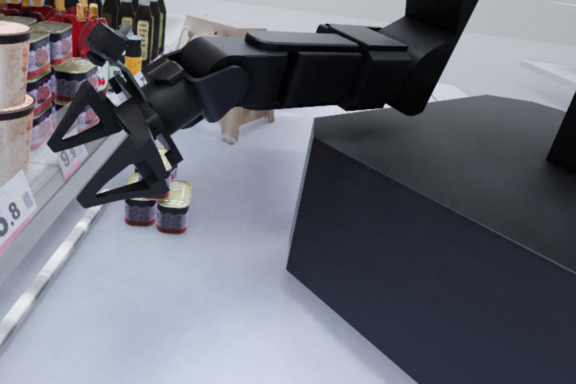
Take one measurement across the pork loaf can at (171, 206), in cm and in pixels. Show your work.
Actual size ≈ 5.4 cm
Edge pixels: (157, 205), (188, 208)
Apparent size = √((188 − 157)² + (208 − 205)²) = 31 px
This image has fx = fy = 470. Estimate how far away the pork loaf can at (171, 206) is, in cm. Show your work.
Depth = focal length × actual size / apparent size = 470 × 5.4 / 31 = 81.9 cm
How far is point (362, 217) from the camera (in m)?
0.56
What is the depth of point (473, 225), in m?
0.45
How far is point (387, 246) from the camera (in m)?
0.53
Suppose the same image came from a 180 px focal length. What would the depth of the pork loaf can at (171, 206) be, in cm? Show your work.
Depth = focal length × actual size / apparent size = 180 × 5.4 / 31 = 31.4 cm
